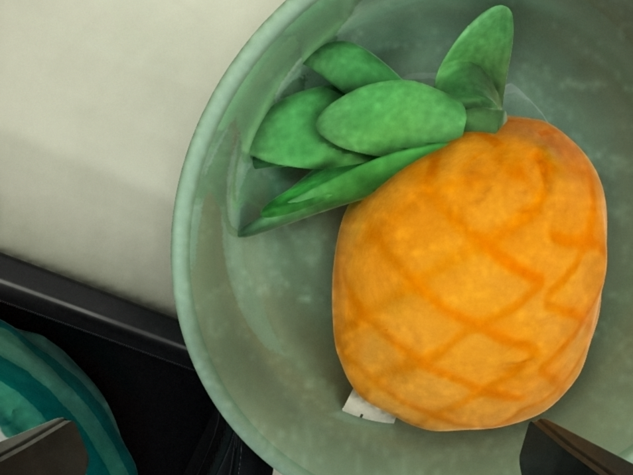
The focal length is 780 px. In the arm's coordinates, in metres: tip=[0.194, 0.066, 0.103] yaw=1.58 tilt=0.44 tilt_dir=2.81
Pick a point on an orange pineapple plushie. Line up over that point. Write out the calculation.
Orange pineapple plushie: at (434, 243)
Where the gripper would land: (258, 227)
Gap right in the image ≈ 0.043 m
Gap up in the image ≈ 0.009 m (measured parallel to the ground, though from here the point appears below the landing spot)
Image right, in the arm's axes = (cos(yaw), sin(yaw)) = (cos(1.58), sin(1.58)) = (-0.009, 1.000)
Image up, in the arm's axes = (-sin(yaw), cos(yaw)) = (-1.000, -0.009)
Move = gap right × image right + gap up × image up = 0.043 × (-0.009, 1.000) + 0.009 × (-1.000, -0.009) = (-0.009, 0.043) m
Goal = tip + move = (0.194, 0.066) + (-0.009, 0.043) = (0.185, 0.109) m
Distance to move = √((-0.009)² + 0.043²) = 0.044 m
Lined up already (within 0.02 m)? 0.044 ≥ 0.02, so no
